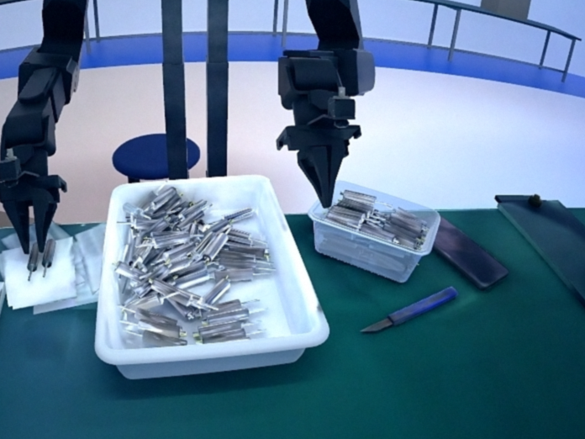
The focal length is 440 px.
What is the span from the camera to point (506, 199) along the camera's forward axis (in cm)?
86.7

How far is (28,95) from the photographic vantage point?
56.5 centimetres

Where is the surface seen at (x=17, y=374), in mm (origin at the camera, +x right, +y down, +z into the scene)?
(-312, 177, 412)

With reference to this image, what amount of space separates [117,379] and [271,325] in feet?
0.63

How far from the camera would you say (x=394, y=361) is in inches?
19.69

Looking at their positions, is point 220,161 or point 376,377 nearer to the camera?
point 376,377

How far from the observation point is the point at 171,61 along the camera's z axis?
85.6cm

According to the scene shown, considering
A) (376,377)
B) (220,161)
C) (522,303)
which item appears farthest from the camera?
(220,161)

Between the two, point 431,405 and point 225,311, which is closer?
point 431,405

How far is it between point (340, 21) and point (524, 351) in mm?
648

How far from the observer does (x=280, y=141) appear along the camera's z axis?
583 mm

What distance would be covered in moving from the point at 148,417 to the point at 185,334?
10.6 centimetres

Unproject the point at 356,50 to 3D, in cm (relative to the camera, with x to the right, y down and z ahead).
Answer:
(12.1, -30.6, 75.5)

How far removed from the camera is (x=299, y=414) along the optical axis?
43.0 cm

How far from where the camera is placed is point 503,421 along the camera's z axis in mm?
436

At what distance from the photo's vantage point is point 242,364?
45.9 cm

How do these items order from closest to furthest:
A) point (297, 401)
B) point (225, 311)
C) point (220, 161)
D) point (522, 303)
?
point (297, 401) → point (225, 311) → point (522, 303) → point (220, 161)

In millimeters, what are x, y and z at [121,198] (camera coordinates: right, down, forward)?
(-263, -34, 645)

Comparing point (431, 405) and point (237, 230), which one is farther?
point (237, 230)

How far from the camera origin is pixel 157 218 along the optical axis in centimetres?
62.0

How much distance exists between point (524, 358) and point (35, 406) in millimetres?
601

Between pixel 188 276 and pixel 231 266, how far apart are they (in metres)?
0.06

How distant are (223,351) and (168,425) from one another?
98mm
